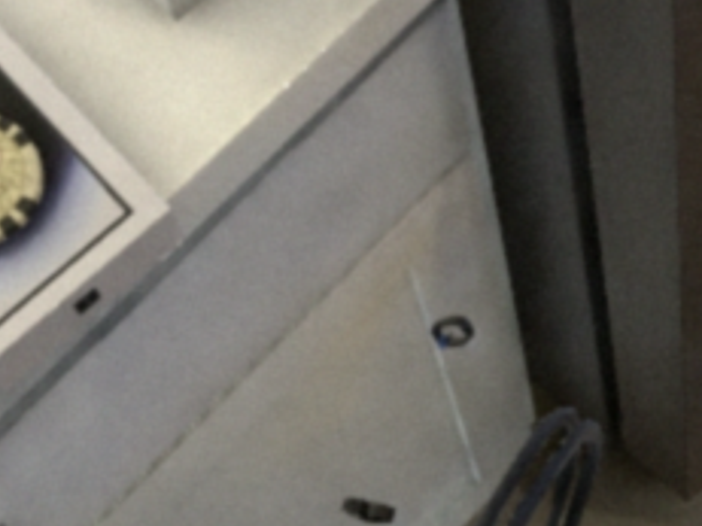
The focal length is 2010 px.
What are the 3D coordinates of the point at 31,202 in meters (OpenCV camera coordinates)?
(-0.127, -0.024, 0.796)

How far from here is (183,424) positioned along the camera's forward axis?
103.8 centimetres

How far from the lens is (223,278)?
0.956 m

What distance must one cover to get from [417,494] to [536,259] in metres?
0.202

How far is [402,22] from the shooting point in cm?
88.1

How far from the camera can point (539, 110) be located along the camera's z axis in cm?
112.7

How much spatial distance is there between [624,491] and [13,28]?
0.964 meters

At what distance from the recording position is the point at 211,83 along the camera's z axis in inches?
33.31

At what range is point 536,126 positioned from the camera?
1.153 metres

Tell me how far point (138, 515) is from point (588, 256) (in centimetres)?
37.6

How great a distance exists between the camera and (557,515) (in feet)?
2.233

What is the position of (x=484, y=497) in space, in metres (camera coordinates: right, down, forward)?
(0.106, 0.185, 1.587)

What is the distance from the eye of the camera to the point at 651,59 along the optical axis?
0.927 m

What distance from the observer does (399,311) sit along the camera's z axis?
1184 mm

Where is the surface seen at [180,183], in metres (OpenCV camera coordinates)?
(-0.070, -0.033, 0.830)
